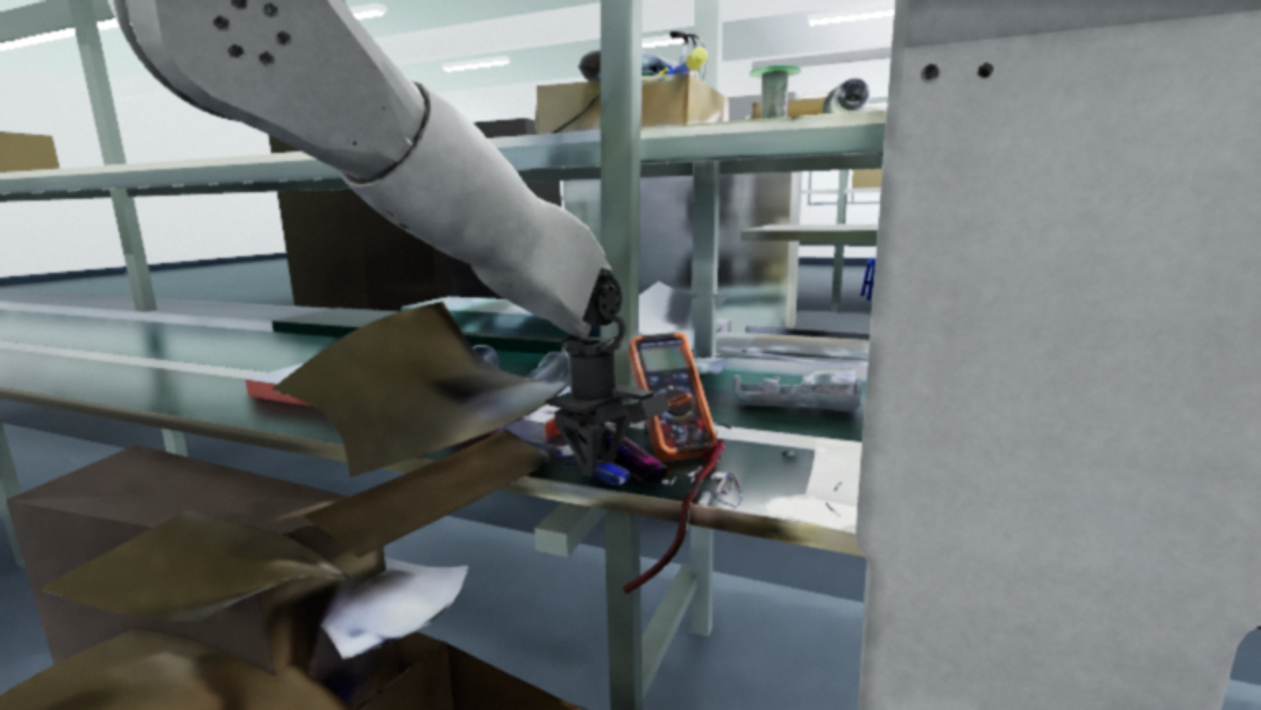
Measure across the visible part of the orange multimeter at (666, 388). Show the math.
Real span ~ 18.8 cm
Endpoints: (651, 335), (687, 458)
Span in pixels = sqrt((687 - 651)**2 + (458 - 335)**2) = 128 px
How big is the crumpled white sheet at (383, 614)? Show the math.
Real span ~ 18.3 cm
Endpoints: (341, 657), (431, 567)
Span in pixels = sqrt((431 - 341)**2 + (657 - 567)**2) = 127 px
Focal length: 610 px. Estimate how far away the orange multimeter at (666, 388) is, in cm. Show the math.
Depth = focal length * real span / span in pixels = 610 * 18.8 / 128 = 89.6 cm
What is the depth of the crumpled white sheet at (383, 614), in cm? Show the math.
Depth = focal length * real span / span in pixels = 610 * 18.3 / 127 = 87.9 cm
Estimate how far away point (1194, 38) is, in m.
0.24
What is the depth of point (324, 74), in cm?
37.6
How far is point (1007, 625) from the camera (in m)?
0.32
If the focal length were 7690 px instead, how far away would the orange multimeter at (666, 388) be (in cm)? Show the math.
Depth = focal length * real span / span in pixels = 7690 * 18.8 / 128 = 1129.5 cm
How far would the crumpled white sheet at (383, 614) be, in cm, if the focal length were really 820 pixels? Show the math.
Depth = focal length * real span / span in pixels = 820 * 18.3 / 127 = 118.2 cm
